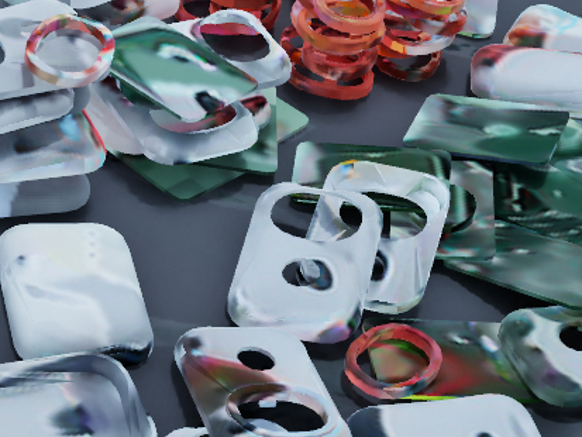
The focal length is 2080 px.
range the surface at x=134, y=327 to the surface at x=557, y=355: 11.3 cm.
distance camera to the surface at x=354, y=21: 62.6 cm.
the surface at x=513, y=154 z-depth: 62.1 cm.
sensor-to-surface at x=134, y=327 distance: 53.6 cm.
